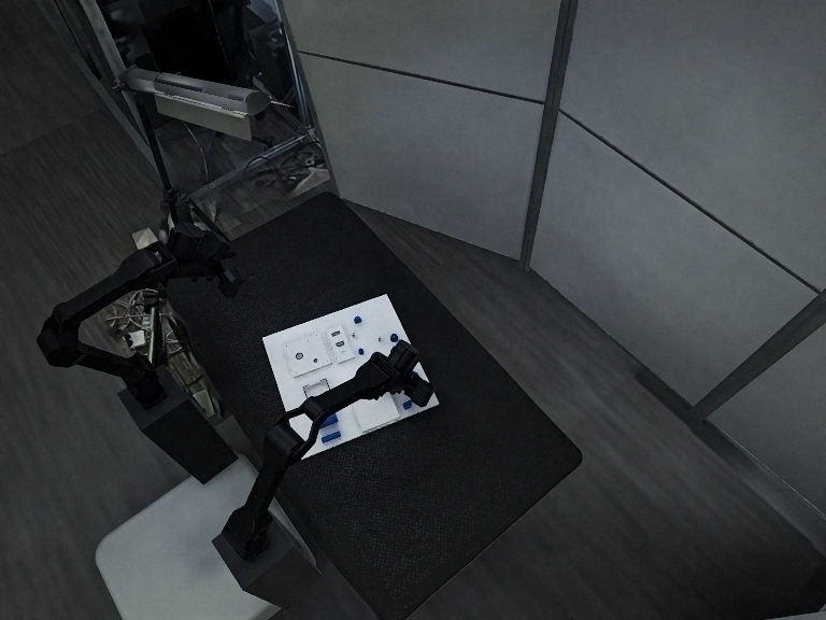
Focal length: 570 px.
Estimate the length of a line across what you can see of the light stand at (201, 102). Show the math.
Real span: about 8.7 cm
Endpoints: (195, 123), (208, 80)
Span in the image = sqrt((208 - 195)^2 + (123 - 80)^2) = 45 px
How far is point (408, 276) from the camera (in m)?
1.75
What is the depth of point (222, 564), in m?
1.79
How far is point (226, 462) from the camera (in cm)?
193.0
